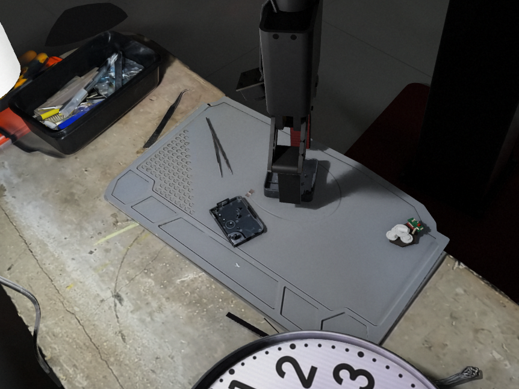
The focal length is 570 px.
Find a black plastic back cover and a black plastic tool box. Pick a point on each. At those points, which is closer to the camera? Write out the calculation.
Black plastic back cover: at (239, 211), depth ≈ 64.0 cm
Black plastic tool box: at (109, 40), depth ≈ 83.0 cm
Depths: 64.0 < 83.0
Closer to the camera: black plastic back cover
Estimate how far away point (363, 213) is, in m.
0.622
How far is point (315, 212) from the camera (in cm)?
63.1
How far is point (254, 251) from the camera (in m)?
0.606
